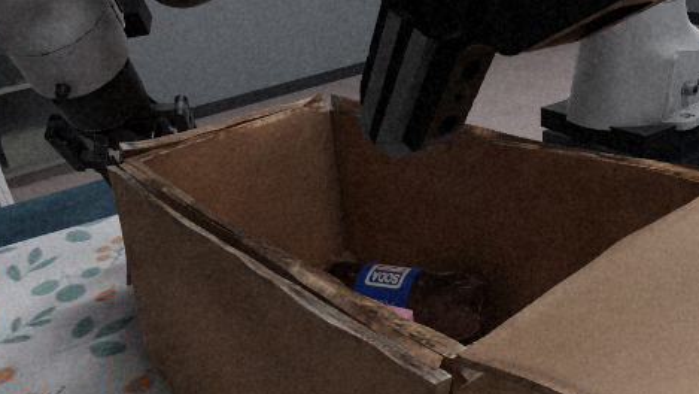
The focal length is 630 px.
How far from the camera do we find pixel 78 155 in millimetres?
602

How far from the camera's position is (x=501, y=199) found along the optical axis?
426mm

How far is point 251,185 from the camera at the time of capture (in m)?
0.532

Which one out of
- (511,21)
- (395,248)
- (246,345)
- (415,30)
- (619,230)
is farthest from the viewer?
(395,248)

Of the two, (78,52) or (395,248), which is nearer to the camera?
(78,52)

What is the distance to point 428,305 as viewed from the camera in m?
0.429

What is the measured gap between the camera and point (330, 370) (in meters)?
0.251

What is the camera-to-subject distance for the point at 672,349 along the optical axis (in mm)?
176

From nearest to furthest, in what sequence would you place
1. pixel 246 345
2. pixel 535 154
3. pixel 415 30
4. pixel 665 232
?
pixel 415 30
pixel 665 232
pixel 246 345
pixel 535 154

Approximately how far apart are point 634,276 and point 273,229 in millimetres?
378

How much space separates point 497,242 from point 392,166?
0.359ft

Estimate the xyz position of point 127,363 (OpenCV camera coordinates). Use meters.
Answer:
(-0.182, 0.137, 0.500)

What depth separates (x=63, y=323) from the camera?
22.39 inches

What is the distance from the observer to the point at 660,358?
17.3cm

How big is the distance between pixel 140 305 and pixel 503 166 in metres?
0.289

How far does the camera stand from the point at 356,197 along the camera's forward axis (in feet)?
1.857

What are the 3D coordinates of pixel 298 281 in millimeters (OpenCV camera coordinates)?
(-22, 36, 264)

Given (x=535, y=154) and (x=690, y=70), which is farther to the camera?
(x=690, y=70)

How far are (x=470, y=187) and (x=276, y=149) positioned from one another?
0.176 m

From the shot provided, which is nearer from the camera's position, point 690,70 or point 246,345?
point 246,345

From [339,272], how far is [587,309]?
278 mm

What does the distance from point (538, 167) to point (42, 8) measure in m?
0.351

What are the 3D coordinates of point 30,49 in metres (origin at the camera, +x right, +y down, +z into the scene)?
(-0.234, -0.107, 0.452)
